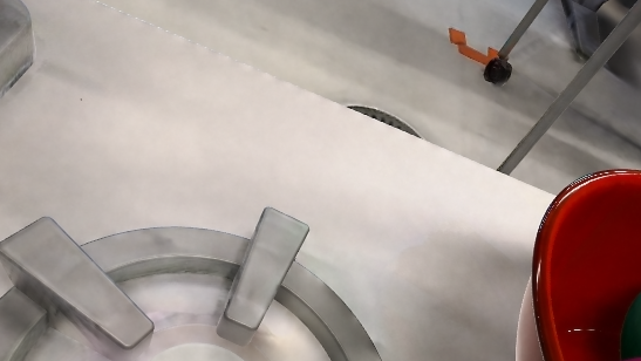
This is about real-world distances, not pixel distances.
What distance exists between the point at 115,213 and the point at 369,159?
0.12m

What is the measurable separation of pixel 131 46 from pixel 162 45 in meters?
0.01

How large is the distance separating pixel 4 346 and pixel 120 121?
107 millimetres

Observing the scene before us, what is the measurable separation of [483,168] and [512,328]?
9.7 cm

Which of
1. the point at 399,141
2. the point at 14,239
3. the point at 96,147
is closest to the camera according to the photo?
the point at 14,239

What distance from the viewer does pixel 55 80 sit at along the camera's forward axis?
0.750 feet

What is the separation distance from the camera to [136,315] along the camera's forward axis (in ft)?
0.49

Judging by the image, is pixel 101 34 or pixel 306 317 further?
pixel 101 34

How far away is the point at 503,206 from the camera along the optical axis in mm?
280

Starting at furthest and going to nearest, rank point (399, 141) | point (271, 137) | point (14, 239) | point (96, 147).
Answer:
1. point (399, 141)
2. point (271, 137)
3. point (96, 147)
4. point (14, 239)

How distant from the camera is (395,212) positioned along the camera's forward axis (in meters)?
0.25

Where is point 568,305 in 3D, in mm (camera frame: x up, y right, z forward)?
(-46, 91, 197)

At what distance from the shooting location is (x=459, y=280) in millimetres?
236

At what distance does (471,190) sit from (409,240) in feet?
0.19

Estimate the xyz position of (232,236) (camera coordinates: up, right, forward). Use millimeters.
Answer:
(-20, -31, 195)

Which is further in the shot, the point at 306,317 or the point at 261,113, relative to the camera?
the point at 261,113

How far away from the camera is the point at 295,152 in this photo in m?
0.25

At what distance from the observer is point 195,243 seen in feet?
0.61

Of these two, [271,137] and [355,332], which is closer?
[355,332]

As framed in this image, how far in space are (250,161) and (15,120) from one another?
0.09 meters

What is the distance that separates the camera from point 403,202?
256 millimetres

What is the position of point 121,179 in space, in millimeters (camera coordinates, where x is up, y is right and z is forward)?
(0, -75, 208)

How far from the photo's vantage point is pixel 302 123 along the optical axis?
0.27 m
